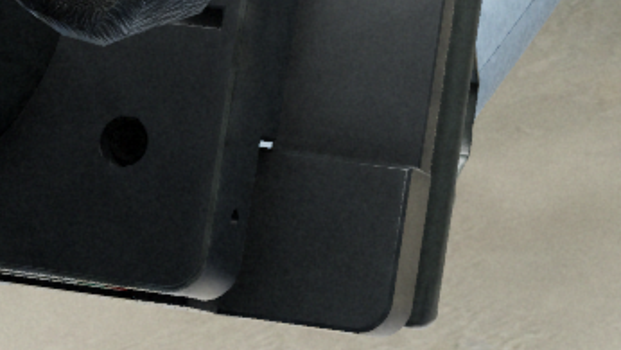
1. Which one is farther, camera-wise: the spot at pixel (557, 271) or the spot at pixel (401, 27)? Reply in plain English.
My answer is the spot at pixel (557, 271).
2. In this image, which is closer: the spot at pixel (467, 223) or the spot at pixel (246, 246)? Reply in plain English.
Looks like the spot at pixel (246, 246).
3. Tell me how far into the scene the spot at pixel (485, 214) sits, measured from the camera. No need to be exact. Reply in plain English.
Somewhere near 84 cm.
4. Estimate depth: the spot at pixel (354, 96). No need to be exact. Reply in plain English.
47 cm or so.
